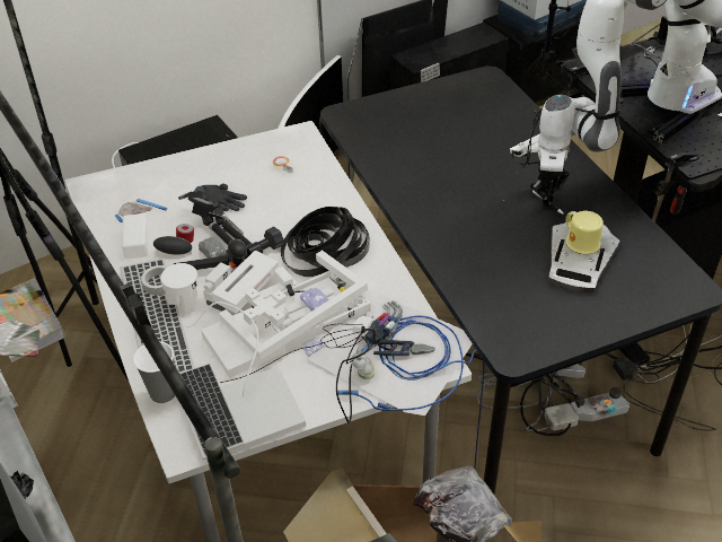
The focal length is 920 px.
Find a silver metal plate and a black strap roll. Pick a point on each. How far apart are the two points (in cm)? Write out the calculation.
Silver metal plate: pixel (578, 264), depth ≈ 251.8 cm
Black strap roll: pixel (318, 216), depth ≈ 266.8 cm
Difference across the image ≈ 73.4 cm
Depth difference = 266.8 − 251.8 = 15.0 cm
Distance = √(difference across the image² + depth difference²) = √(73.4² + 15.0²) = 74.9 cm
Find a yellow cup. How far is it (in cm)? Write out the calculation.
Position in the image: (588, 237)
Edge pixels: (584, 211), (584, 254)
Size in the image = 254 − 211 = 43 px
True size ≈ 11.8 cm
Depth = focal length × true size ÷ size in the image = 920 × 11.8 ÷ 43 = 252.5 cm
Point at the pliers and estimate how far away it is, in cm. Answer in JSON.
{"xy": [424, 348], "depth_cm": 235.2}
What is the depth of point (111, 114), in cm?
349.5
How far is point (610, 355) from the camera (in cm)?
326.2
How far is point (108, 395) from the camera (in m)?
3.186
